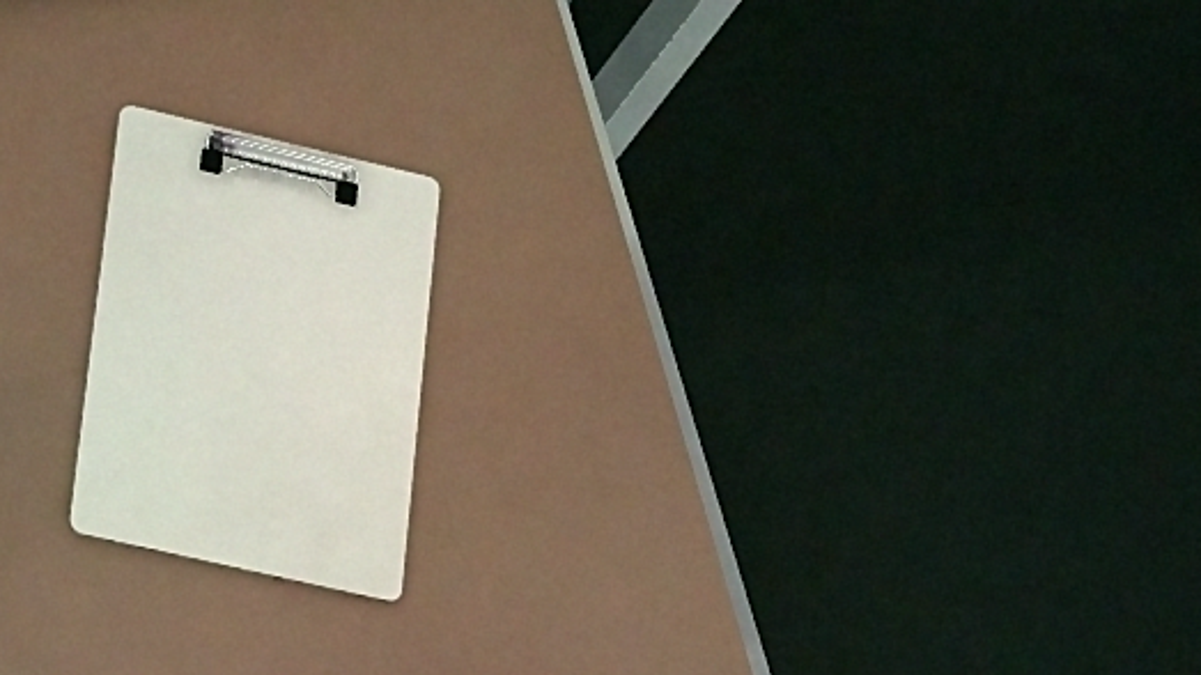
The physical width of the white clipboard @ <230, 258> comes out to 0.2 m.
